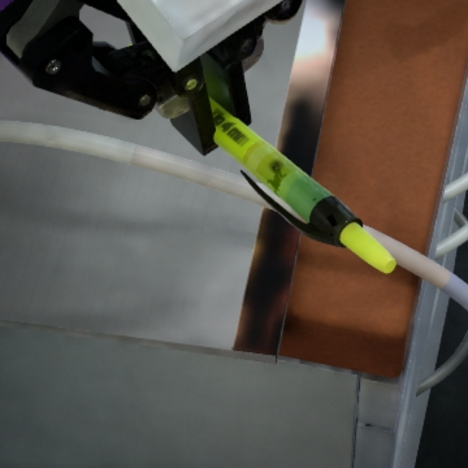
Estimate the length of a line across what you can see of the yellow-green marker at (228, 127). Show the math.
Real size ≈ 1.2 cm
Opposite edges: (215, 143), (237, 118)
Size in pixels = sqrt((237 - 215)^2 + (143 - 118)^2) = 33 px
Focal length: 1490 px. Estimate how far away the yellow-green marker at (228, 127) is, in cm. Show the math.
Depth = focal length * real size / size in pixels = 1490 * 1.2 / 33 = 54.2 cm
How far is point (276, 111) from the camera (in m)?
0.687
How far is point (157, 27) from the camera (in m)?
0.347
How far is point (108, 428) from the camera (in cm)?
75.4
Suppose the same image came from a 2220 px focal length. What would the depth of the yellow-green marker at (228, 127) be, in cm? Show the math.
Depth = focal length * real size / size in pixels = 2220 * 1.2 / 33 = 80.7 cm
